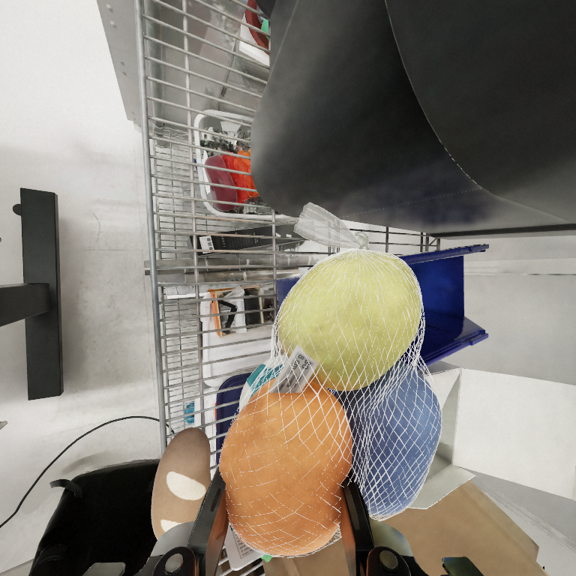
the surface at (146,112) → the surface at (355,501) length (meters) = 0.353
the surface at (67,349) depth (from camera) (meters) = 0.791
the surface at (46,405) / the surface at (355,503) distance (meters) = 1.117
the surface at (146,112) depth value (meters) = 0.243
